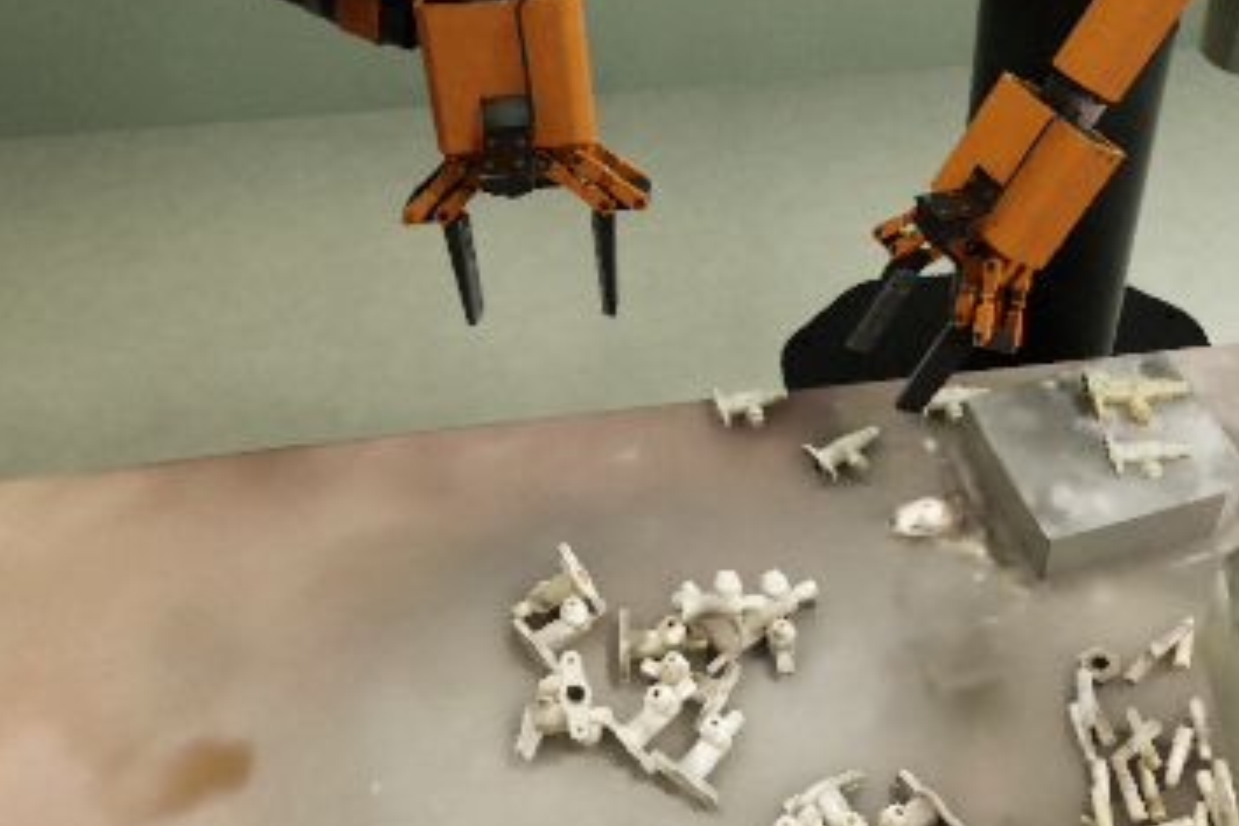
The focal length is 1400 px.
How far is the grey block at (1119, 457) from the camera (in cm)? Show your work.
Real size ≈ 14.7 cm
Edge pixels: (990, 493), (1222, 430)
Apparent size = sqrt((1222 - 990)^2 + (493 - 430)^2) = 240 px
Depth = focal length * real size / apparent size = 1400 * 14.7 / 240 = 85.8 cm
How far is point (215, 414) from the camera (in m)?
2.143
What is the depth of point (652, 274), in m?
2.308
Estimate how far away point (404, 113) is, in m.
2.704
